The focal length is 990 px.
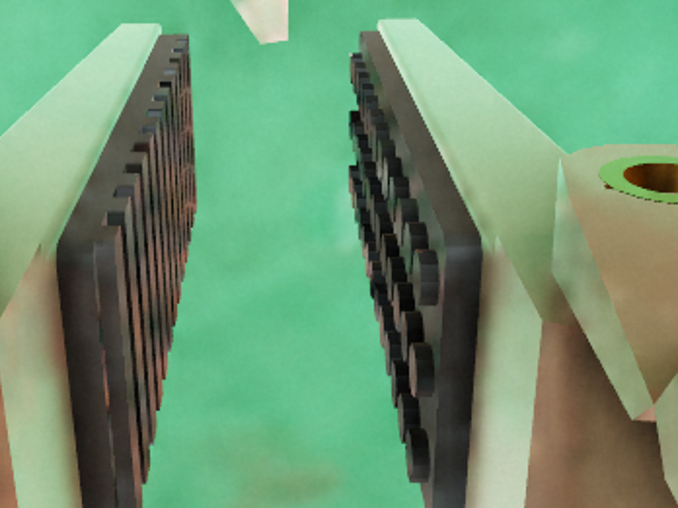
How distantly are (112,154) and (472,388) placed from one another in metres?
0.028

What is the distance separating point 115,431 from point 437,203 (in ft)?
0.074

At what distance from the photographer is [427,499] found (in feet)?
0.200

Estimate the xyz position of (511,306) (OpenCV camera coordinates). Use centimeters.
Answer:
(0.8, 0.2, 4.7)

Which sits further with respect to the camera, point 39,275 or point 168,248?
point 168,248

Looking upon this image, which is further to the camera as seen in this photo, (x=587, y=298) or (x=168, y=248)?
(x=168, y=248)

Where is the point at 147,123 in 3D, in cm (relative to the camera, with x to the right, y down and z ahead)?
(-1.4, -1.0, 7.1)

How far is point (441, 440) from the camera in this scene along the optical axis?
57 mm

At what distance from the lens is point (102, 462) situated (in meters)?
0.057

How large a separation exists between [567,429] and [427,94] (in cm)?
3.8

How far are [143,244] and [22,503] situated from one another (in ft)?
0.074

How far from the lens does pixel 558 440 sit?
4.3 cm

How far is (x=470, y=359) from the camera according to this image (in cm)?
5.5

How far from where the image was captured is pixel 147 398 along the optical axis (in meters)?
0.066

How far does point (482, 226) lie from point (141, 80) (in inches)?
1.58

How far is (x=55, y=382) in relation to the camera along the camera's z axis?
0.051 metres

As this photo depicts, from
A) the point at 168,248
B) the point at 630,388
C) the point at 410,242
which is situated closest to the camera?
the point at 630,388

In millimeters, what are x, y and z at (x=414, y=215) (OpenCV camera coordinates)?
(5, -2, 62)

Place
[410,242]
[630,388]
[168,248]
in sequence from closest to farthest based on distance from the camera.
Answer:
[630,388] < [410,242] < [168,248]

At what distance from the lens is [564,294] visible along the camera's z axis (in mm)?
43

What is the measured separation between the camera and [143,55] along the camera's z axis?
0.288 ft

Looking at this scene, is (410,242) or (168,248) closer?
(410,242)
